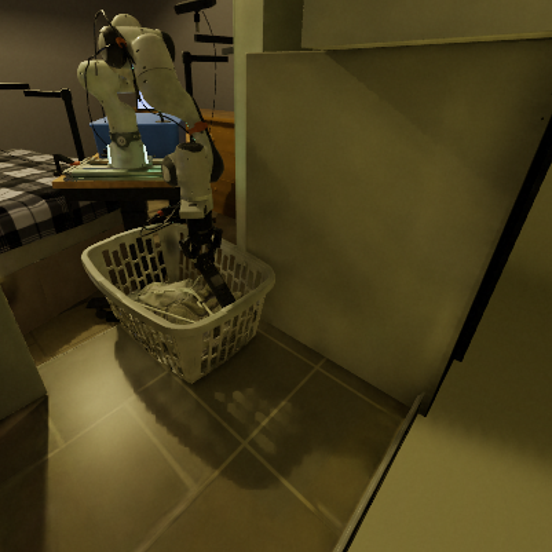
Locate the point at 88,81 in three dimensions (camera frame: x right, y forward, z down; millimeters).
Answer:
(-670, 1035, -697)

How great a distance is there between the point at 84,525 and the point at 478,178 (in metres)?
0.97

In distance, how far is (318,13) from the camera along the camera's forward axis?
0.55 meters

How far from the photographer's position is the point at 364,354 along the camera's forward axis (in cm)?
92.0

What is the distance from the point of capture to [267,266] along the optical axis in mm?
976

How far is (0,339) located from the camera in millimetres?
693

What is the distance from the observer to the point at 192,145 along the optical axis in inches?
30.89

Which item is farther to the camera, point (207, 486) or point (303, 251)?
point (303, 251)

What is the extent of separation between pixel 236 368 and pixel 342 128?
70.5 cm

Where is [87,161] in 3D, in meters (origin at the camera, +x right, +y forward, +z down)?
(-0.863, 1.350, -0.526)

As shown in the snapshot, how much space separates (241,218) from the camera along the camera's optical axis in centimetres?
133.4

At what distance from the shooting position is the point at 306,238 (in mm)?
878

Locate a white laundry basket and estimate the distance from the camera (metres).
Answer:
(121,303), 0.786 metres

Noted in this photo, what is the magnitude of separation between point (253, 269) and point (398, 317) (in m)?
0.44

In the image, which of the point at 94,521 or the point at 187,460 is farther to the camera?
the point at 187,460

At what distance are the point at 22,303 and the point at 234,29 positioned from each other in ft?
4.88

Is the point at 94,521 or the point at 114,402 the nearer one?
the point at 94,521

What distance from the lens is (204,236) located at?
912mm
